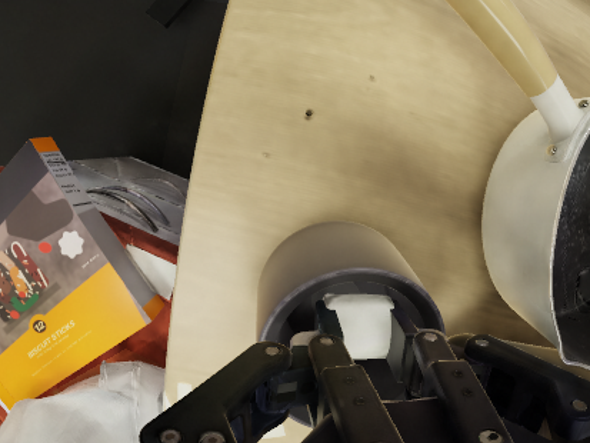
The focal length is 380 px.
Looking at this photo, is the spot at (529, 227) or the white saucepan located at (569, 226) farther from where the picture was taken? -> the white saucepan located at (569, 226)
Which would the camera see as farther away: the spot at (386, 299) or the orange rectangular box located at (3, 277)? -> the orange rectangular box located at (3, 277)
How far does the spot at (32, 246) lie from the point of view of this shot? [m] Round it. -> 0.37 m
How far does the orange rectangular box located at (3, 277) sit from the white saucepan located at (569, 226)? [m] Round it. -> 0.59 m
Between the spot at (407, 385) and the spot at (529, 227), how far is it? [m] Round it. -> 0.10 m
From the camera, how far is the spot at (102, 279)? [m] Round it. -> 0.37 m
How far does the camera sit from the spot at (526, 250)? [m] Round it. -> 0.17 m
